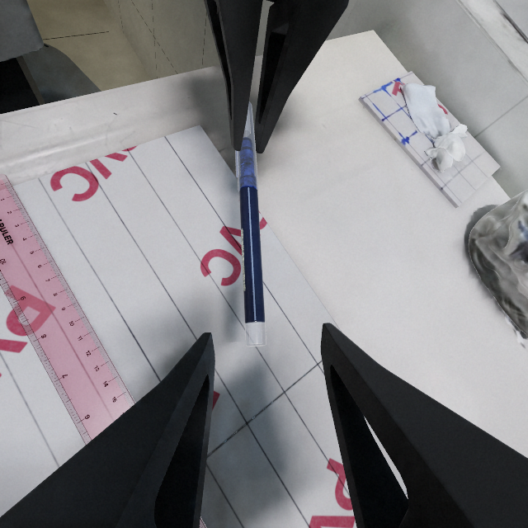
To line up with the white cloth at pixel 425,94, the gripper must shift right.
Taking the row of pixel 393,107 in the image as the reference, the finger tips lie below it.
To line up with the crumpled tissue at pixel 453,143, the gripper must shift right.
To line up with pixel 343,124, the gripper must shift right.
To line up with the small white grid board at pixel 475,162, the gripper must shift right.
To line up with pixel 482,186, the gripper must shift right.
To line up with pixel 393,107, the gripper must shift right.
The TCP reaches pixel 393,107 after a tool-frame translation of 14.8 centimeters to the right, 6.4 centimeters up and 27.4 centimeters forward.
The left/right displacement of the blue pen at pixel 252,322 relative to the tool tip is 0.6 centimeters to the left.
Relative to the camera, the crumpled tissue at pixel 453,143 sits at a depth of 30.3 centimeters.
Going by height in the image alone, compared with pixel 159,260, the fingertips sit lower.
